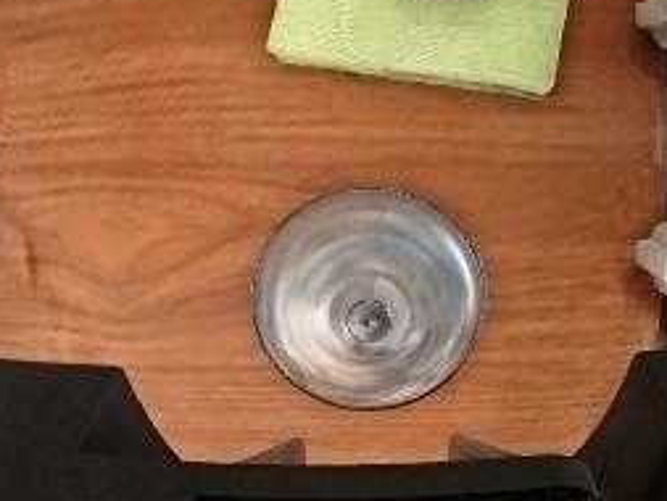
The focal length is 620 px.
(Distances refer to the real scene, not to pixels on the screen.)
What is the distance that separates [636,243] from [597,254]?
0.059ft

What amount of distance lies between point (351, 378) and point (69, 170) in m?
0.140

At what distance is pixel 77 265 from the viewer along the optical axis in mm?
243

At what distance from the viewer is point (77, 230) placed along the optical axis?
239mm

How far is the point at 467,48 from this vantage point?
0.685ft

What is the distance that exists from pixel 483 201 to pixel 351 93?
6.4 centimetres

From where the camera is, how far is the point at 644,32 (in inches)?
8.30

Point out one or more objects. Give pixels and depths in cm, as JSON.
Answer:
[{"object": "silver pot lid", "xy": [386, 304], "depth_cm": 22.4}]

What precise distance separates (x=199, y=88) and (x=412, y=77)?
80 mm

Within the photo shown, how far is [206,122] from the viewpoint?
0.227 m

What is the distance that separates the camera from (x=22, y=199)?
238 mm

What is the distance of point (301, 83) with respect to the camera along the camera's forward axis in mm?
222

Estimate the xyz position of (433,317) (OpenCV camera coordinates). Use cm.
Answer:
(3.7, 2.5, 22.7)

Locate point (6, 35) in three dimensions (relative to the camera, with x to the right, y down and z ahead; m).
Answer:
(-0.137, -0.088, 0.222)

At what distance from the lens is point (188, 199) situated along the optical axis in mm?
234

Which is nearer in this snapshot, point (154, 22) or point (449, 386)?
point (154, 22)
